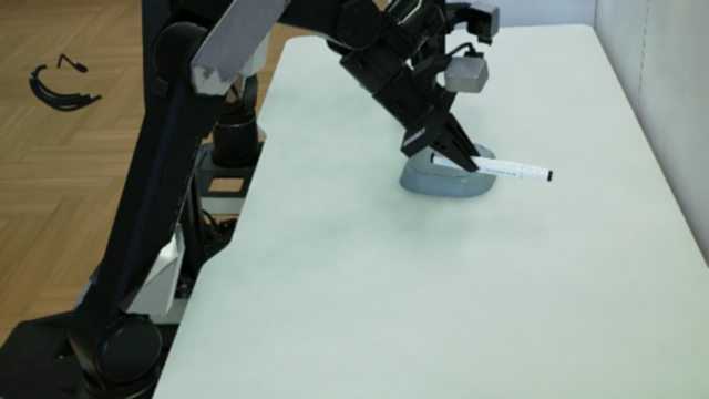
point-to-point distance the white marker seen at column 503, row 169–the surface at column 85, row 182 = 1.99 m
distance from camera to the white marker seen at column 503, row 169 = 1.07 m
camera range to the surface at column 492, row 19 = 1.24 m
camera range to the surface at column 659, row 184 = 1.17 m
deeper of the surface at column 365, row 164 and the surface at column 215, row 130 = the surface at column 215, row 130
